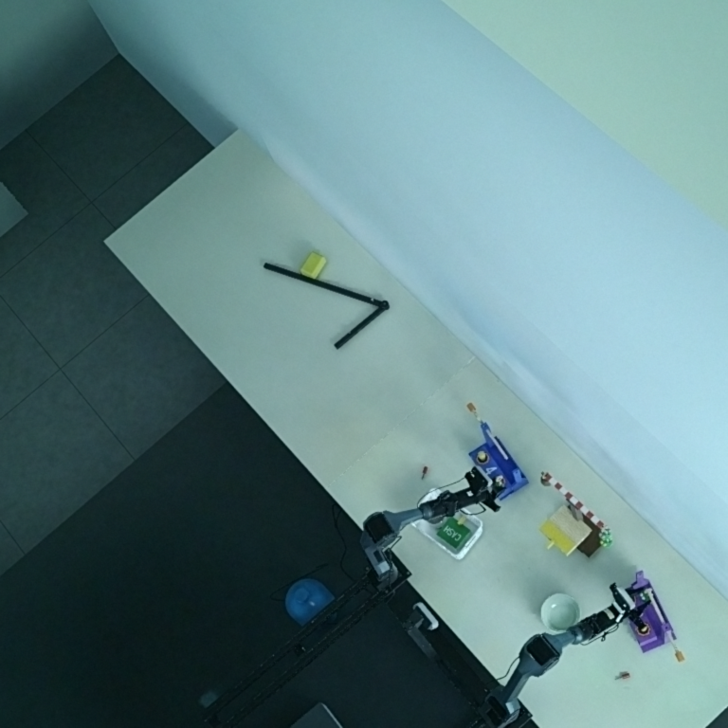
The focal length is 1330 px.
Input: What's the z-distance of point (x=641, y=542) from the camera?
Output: 4.31 m
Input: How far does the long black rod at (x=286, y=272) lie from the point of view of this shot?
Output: 4.97 m
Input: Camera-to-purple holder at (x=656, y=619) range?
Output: 4.20 m
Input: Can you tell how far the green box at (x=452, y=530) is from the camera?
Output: 4.42 m
